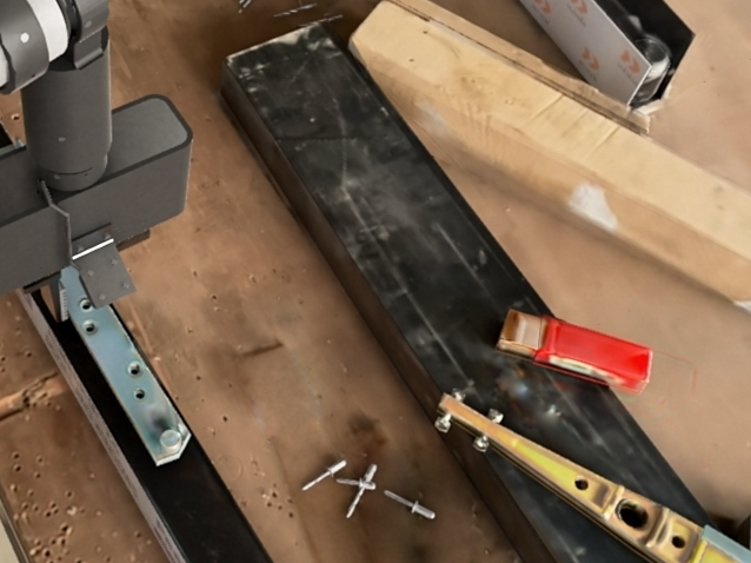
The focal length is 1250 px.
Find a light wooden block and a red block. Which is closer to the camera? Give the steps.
Light wooden block: at (627, 184), depth ≈ 94.8 cm
Red block: at (531, 344), depth ≈ 84.7 cm
Depths: 84.7 < 94.8
Closer: red block
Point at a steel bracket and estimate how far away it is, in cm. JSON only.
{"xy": [118, 355], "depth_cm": 81.5}
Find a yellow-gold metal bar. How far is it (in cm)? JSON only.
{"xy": [546, 469], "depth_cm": 79.9}
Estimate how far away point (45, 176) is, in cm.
70.9
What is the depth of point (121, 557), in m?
0.80
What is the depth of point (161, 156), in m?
0.73
